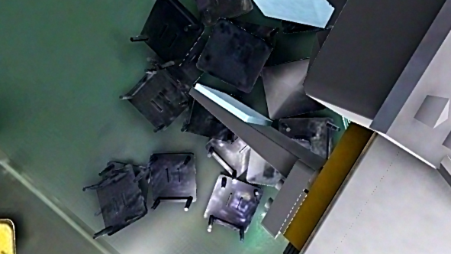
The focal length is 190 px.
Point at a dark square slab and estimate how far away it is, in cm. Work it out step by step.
Location: (230, 54)
Opposite edges: (206, 41), (261, 69)
Size in the image = sqrt((261 - 206)^2 + (69 - 41)^2) = 62 px
Actual size: about 4.4 cm
Depth = focal length * actual size / size in the image = 190 * 4.4 / 62 = 13.5 cm
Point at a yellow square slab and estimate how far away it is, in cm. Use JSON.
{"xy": [4, 236], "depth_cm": 16.8}
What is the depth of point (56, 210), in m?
0.178
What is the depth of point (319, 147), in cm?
15.8
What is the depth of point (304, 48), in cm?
15.4
